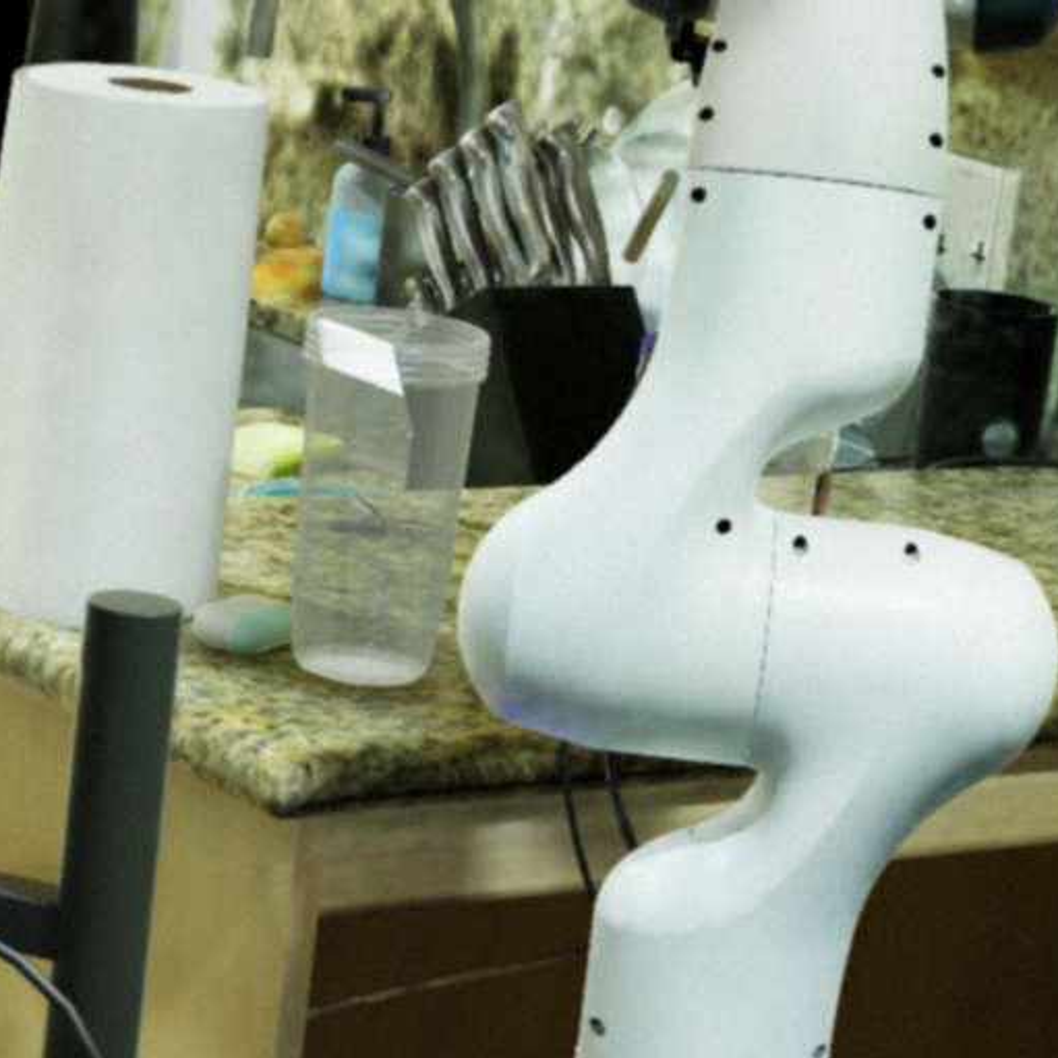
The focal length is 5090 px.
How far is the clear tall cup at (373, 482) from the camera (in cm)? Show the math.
Real span ≈ 20.5 cm
Endpoints: (341, 681), (402, 310)
Apparent span = √((402 - 341)² + (681 - 310)²) = 376 px
Distance from the camera = focal length · real span / apparent span = 5090 · 20.5 / 376 = 277.5 cm
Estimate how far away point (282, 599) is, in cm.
288.5
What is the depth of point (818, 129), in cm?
210.9
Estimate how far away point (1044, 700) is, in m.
2.157
